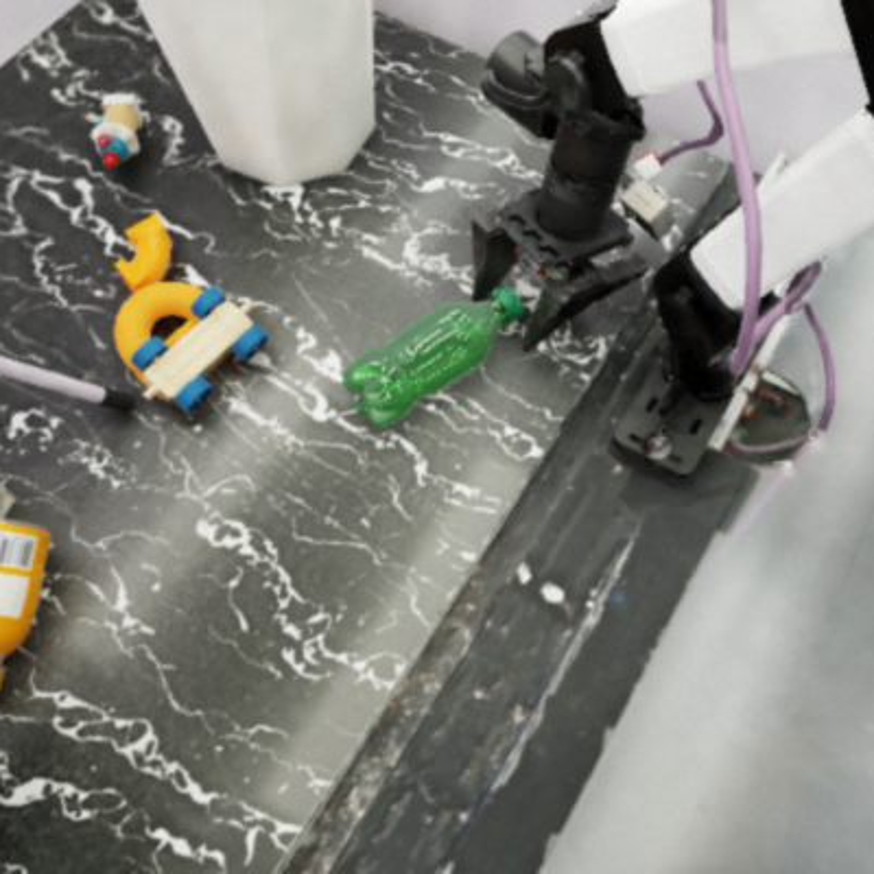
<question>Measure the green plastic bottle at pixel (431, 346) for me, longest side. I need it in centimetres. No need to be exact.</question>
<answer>around 15 centimetres</answer>
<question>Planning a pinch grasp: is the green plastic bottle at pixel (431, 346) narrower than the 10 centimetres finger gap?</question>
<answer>yes</answer>
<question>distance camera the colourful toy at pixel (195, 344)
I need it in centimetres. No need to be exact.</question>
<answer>around 74 centimetres</answer>
